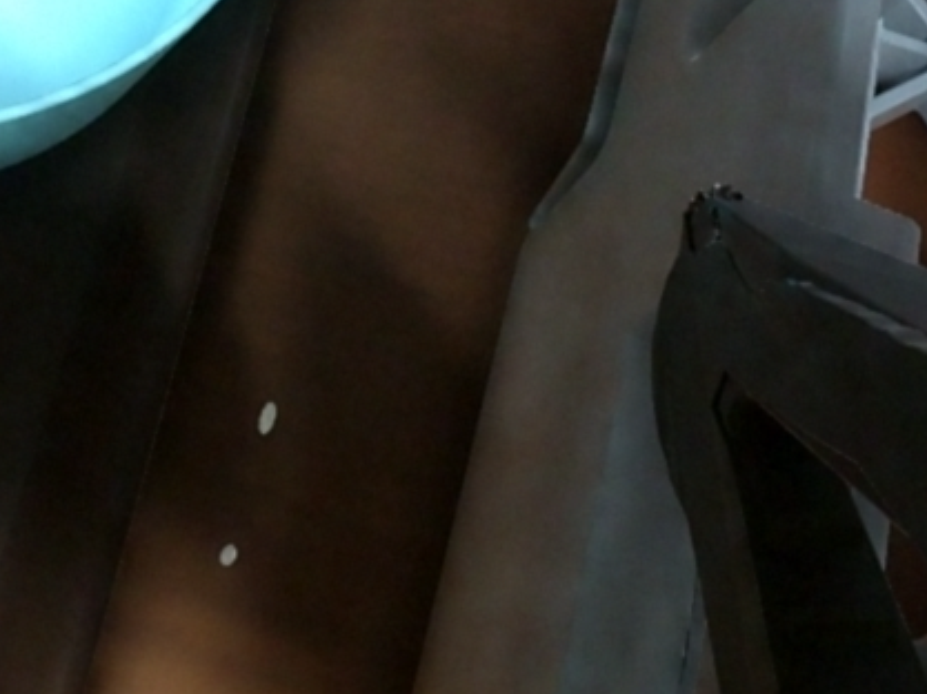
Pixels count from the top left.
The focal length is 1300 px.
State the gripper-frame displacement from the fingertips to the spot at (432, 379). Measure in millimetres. 24 to the right, 80 down, 86 forward
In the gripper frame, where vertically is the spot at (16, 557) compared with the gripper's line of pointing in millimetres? 86 down
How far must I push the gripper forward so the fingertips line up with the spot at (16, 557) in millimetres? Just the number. 55
